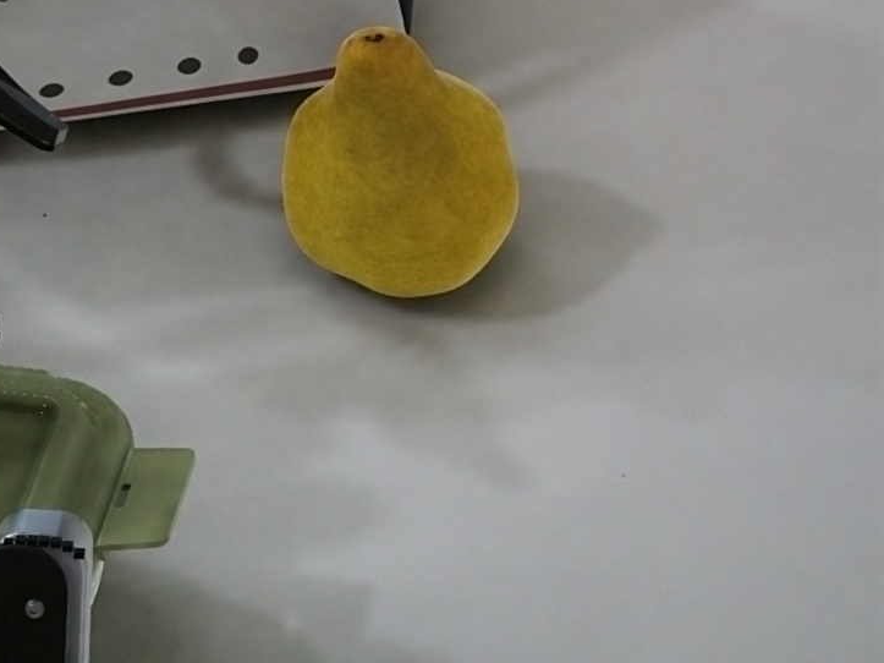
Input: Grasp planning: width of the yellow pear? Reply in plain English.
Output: The real width of the yellow pear is roughly 7 centimetres.
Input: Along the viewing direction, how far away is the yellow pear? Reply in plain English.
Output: The yellow pear sits 151 centimetres from the camera.
